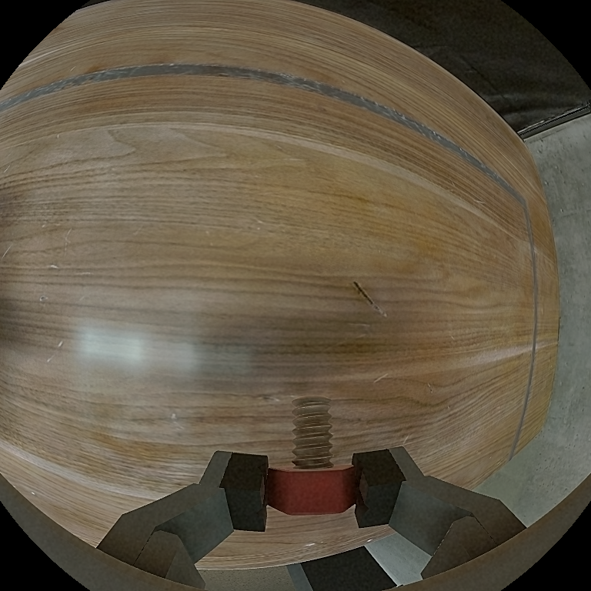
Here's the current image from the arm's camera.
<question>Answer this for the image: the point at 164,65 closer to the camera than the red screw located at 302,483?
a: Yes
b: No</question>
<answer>b</answer>
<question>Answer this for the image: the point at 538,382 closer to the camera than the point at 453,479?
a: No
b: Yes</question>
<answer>a</answer>
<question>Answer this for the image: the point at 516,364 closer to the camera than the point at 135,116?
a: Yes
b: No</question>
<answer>b</answer>
